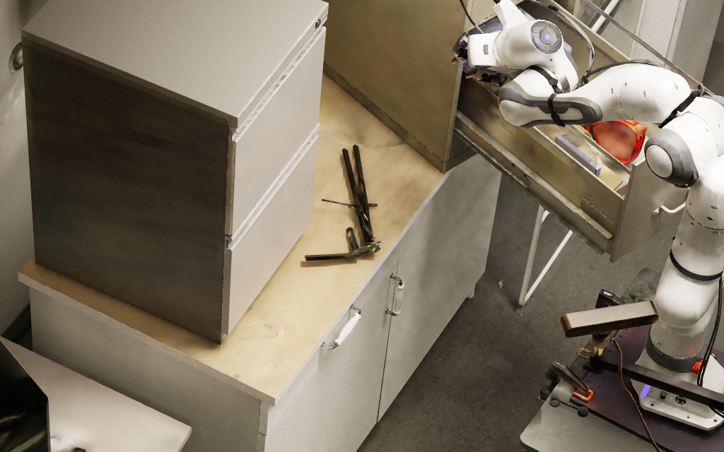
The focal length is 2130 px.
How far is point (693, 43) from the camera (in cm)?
594.5
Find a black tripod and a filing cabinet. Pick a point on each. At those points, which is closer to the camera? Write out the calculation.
Black tripod: at (363, 222), depth ≈ 470.7 cm
Filing cabinet: at (153, 116), depth ≈ 409.0 cm
Compare the depths: 409.0 < 470.7
Closer: filing cabinet
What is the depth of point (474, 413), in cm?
554.3
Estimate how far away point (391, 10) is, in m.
4.728
